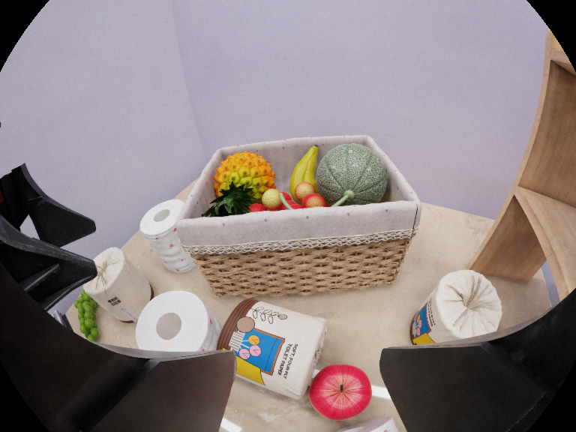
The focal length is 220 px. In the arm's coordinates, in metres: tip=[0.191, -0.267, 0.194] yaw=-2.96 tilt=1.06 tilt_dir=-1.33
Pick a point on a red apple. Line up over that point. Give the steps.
Red apple: at (343, 394)
Spot straight below the gripper: (312, 387)
Gap right in the image ≈ 0.035 m
Gap up in the image ≈ -0.013 m
Image right, in the arm's axes = (cos(yaw), sin(yaw)) = (cos(-2.96), sin(-2.96)) = (-0.984, -0.181)
Image up, in the arm's axes = (-sin(yaw), cos(yaw)) = (0.181, -0.984)
Move = gap right × image right + gap up × image up = 0.035 × (-0.984, -0.181) + (-0.013) × (0.181, -0.984) = (-0.037, 0.006) m
Target = tip + move = (0.191, -0.267) + (-0.037, 0.006) = (0.154, -0.261) m
Distance to move = √((-0.037)² + 0.006²) = 0.037 m
Lined up before the move (within 0.02 m)? 0.037 ≥ 0.02, so no
